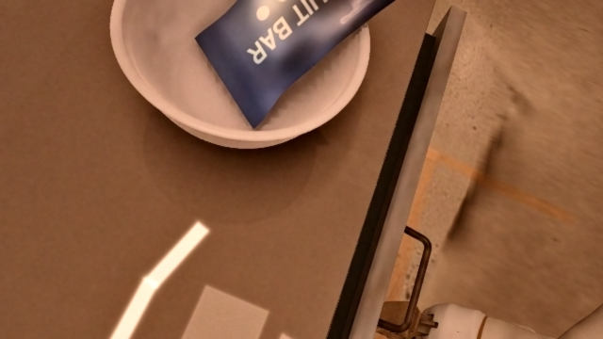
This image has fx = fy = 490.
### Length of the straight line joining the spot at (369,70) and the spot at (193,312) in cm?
19.7

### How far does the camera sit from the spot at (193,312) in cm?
26.1

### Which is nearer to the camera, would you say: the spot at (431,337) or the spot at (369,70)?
spot at (369,70)

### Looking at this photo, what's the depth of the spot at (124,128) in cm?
29.3

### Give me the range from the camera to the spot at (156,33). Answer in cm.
28.0

